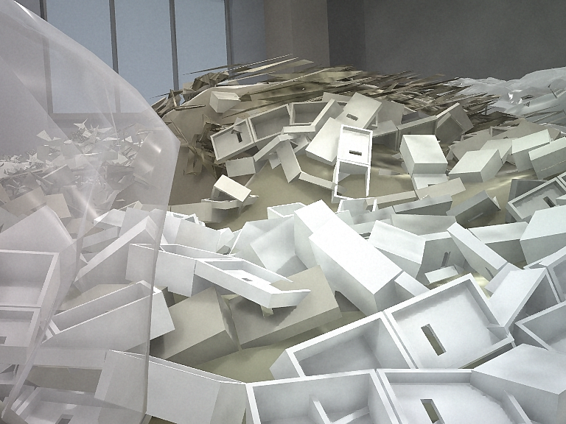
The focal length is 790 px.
[INFO] distance from camera to the spot at pixel column 407, row 228: 30.3cm.
[INFO] camera distance the spot at pixel column 431, row 124 minus the spot at pixel column 368, row 223: 18.5cm.
[INFO] depth at the spot at pixel column 504, row 235: 27.7cm.
